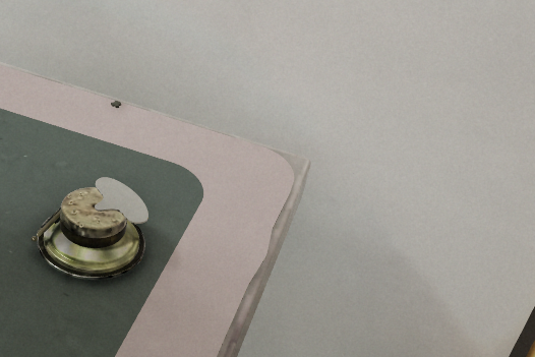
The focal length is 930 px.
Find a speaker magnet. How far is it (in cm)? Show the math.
Pixel: (94, 241)
Endpoints: (56, 211), (124, 273)
Span in the image = √((124 - 56)² + (273 - 211)²) = 92 px
Actual span ≈ 5.6 cm
Distance from the camera = focal length · actual span / span in the image = 930 · 5.6 / 92 = 56.6 cm
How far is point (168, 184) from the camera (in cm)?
61.8
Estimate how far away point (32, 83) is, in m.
0.68
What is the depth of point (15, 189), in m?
0.58
